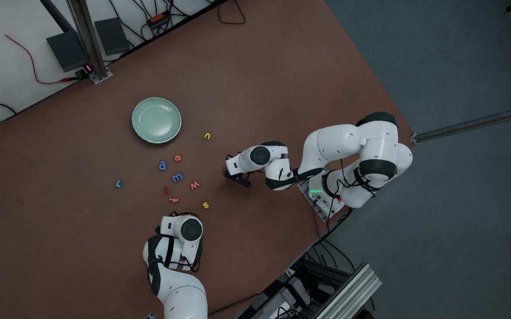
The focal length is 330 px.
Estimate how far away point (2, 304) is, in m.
1.164
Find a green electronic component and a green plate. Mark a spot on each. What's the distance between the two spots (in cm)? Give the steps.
Green electronic component: pixel (84, 71), depth ≈ 135.2 cm
Green plate: pixel (153, 123), depth ≈ 138.9 cm
Difference in the image plane ≈ 34.9 cm
Depth difference = 138.9 - 135.2 = 3.7 cm
Distance = sqrt(difference in the image plane^2 + depth difference^2) = sqrt(34.9^2 + 3.7^2) = 35.1 cm
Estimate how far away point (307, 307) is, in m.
1.674
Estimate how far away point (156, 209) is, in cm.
137.1
